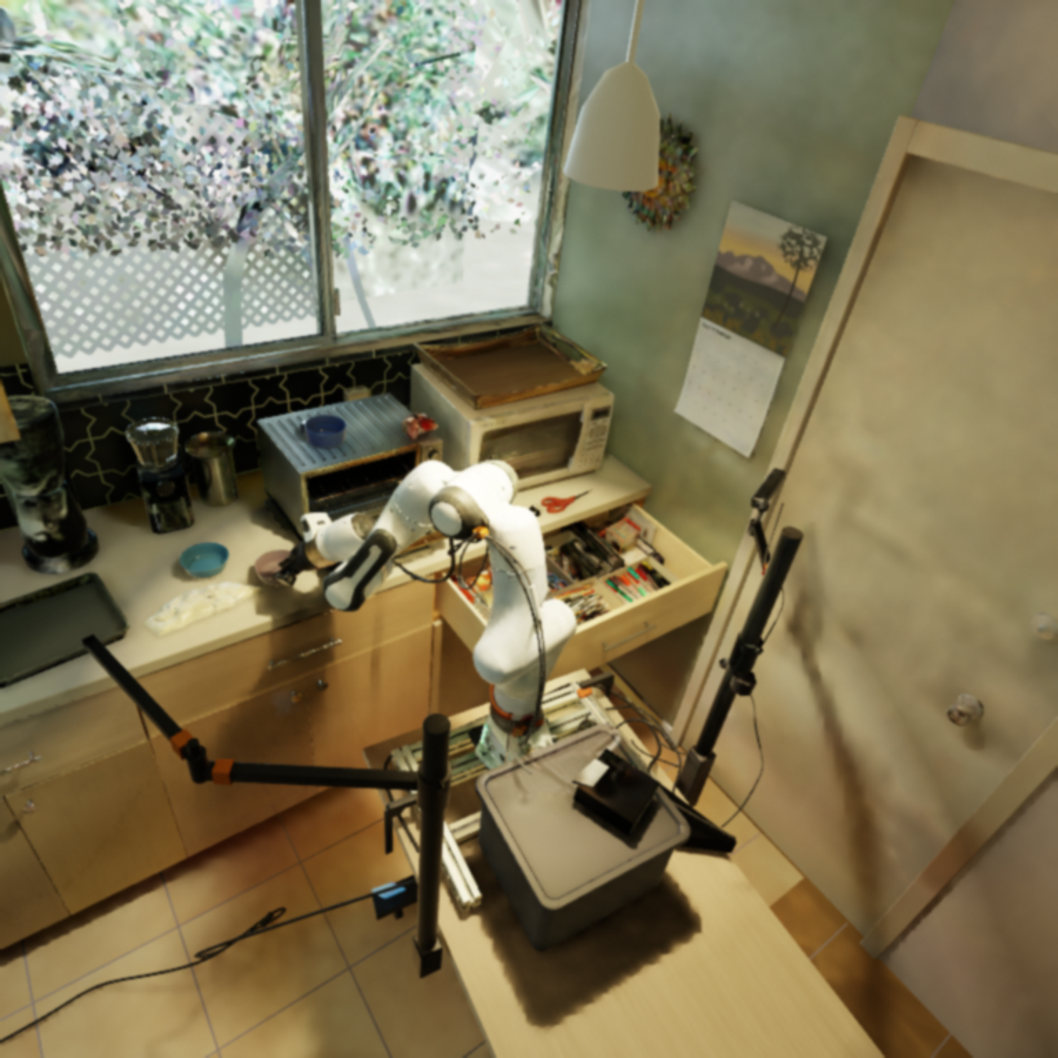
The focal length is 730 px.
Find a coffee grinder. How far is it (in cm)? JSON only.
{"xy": [157, 444], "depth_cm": 188.7}
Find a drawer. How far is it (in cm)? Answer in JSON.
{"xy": [269, 667], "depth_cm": 186.5}
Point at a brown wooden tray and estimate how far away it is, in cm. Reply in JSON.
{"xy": [499, 378], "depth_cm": 230.5}
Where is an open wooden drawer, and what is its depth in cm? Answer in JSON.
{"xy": [661, 604], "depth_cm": 215.6}
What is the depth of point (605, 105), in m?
1.010
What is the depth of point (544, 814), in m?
1.423
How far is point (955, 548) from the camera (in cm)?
170.7
